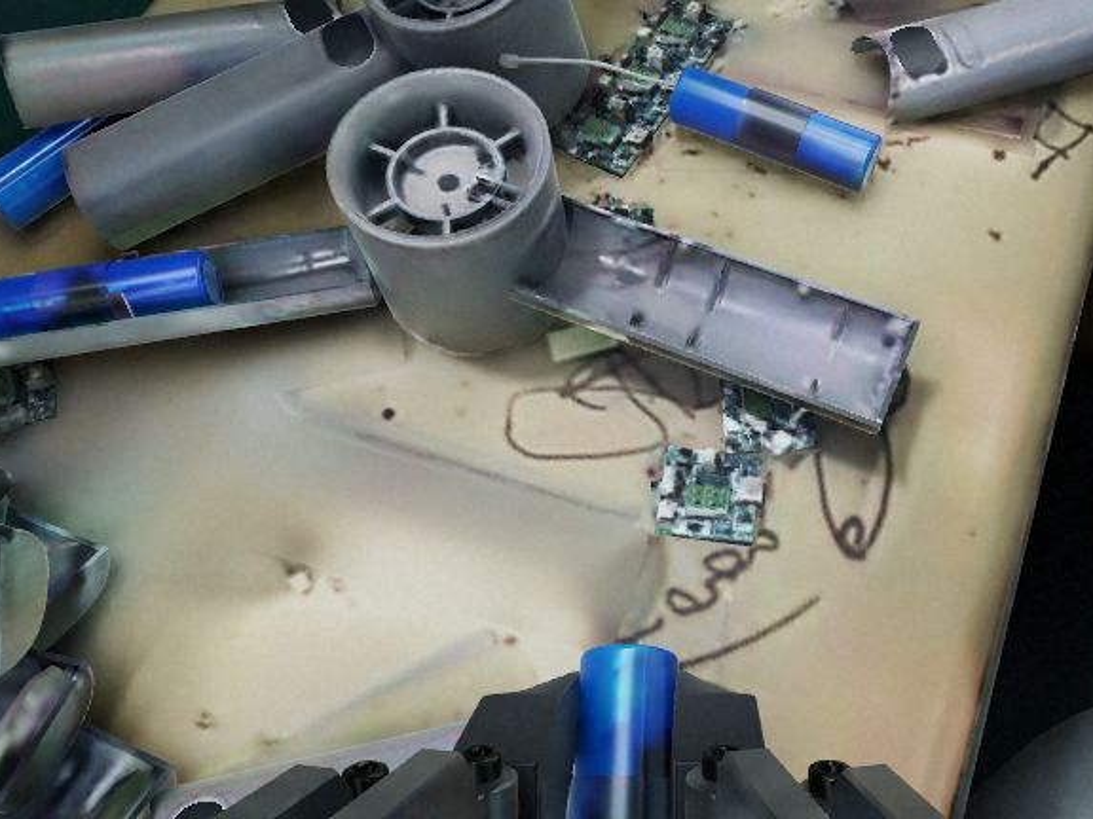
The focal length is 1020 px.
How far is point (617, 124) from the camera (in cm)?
31.9
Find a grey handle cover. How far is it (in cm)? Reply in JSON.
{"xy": [1023, 61], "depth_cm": 31.2}
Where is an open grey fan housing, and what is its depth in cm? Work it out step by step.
Position in the image: (427, 152)
Edges: (332, 133), (810, 411)
Size in the image = √((810 - 332)² + (411 - 133)²) = 553 px
True size ≈ 13.8 cm
Distance = focal length × true size / size in the image = 1020 × 13.8 / 553 = 25.5 cm
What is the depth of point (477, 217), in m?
0.254
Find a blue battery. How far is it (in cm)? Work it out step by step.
Position in the image: (790, 124)
Edges: (682, 126), (702, 70)
Size in the image = √((702 - 682)² + (126 - 70)²) = 59 px
True size ≈ 1.8 cm
Distance = focal length × true size / size in the image = 1020 × 1.8 / 59 = 31.1 cm
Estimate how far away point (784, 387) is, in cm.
25.9
